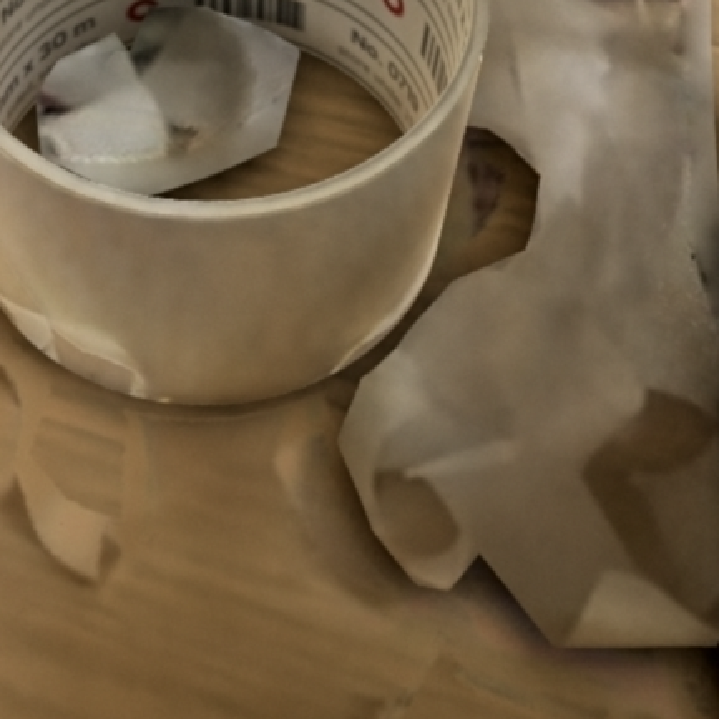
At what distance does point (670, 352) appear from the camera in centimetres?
26.6

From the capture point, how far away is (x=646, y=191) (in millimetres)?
276

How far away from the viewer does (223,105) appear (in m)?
0.284

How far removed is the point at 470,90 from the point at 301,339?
1.90 inches

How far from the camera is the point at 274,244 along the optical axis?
0.748 feet

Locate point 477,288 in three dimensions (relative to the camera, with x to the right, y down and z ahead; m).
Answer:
(0.020, -0.012, 0.269)

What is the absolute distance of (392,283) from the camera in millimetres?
259

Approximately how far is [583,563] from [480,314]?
4.5 cm

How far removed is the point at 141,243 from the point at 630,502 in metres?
0.088

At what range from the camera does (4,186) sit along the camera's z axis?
0.757ft

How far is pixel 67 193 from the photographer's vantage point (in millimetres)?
221

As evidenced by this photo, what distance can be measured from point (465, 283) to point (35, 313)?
0.239 feet

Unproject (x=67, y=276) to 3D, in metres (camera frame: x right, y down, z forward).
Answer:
(-0.045, -0.013, 0.241)

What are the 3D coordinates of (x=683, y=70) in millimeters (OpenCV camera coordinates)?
(61, -55, 302)

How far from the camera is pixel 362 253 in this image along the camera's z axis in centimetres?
24.2

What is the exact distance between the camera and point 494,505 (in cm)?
24.9
